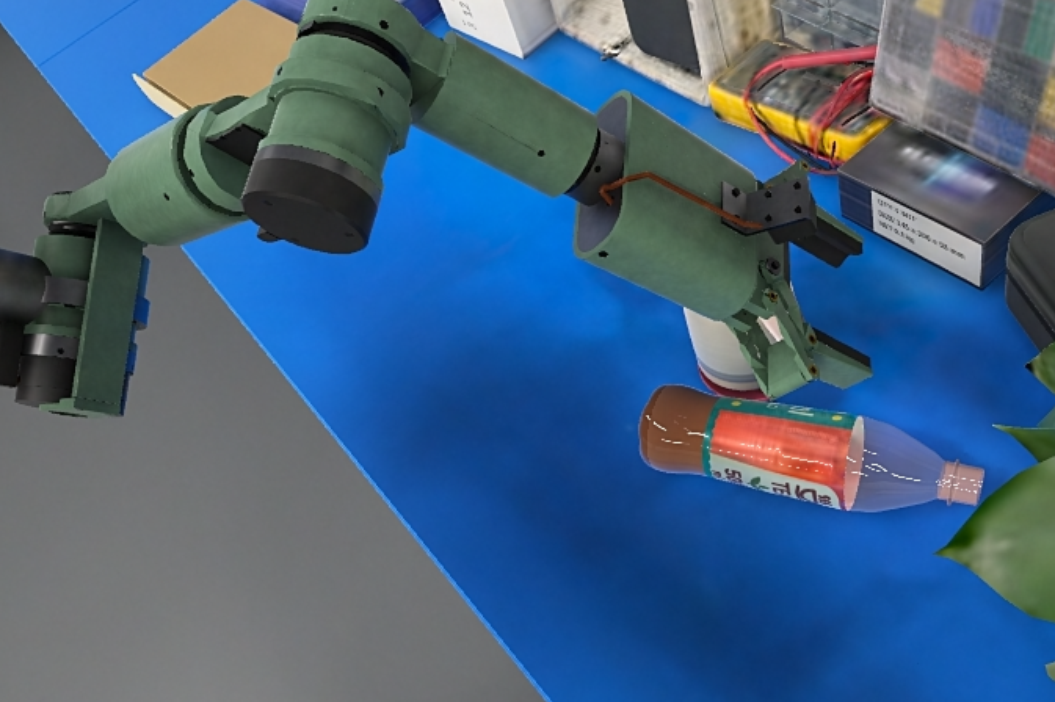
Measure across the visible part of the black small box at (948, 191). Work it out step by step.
Real size ≈ 8.3 cm
Edges: (916, 256), (967, 155)
Size in pixels = √((967 - 916)² + (256 - 155)²) = 113 px
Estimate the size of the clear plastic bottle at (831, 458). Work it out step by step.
Real size ≈ 22.7 cm
Edges: (639, 420), (981, 488)
Size in pixels = √((981 - 639)² + (488 - 420)²) = 349 px
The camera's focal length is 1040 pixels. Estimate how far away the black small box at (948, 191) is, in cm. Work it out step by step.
Distance = focal length × real size / size in pixels = 1040 × 8.3 / 113 = 76.4 cm
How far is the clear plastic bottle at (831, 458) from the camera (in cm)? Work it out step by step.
Distance = focal length × real size / size in pixels = 1040 × 22.7 / 349 = 67.6 cm
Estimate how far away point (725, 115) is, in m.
0.963
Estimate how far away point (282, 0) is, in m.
1.265
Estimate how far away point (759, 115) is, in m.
0.925
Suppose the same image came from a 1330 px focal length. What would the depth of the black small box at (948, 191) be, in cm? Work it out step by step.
Distance = focal length × real size / size in pixels = 1330 × 8.3 / 113 = 97.7 cm
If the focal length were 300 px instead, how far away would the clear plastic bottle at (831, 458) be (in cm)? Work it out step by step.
Distance = focal length × real size / size in pixels = 300 × 22.7 / 349 = 19.5 cm
